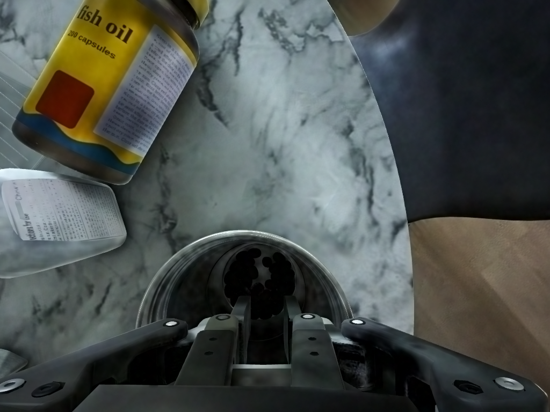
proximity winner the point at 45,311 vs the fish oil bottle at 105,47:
The fish oil bottle at 105,47.
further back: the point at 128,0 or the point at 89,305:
The point at 89,305.
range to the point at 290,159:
10.1 in.
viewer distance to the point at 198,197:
10.0 in.
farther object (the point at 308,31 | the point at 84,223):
The point at 308,31.
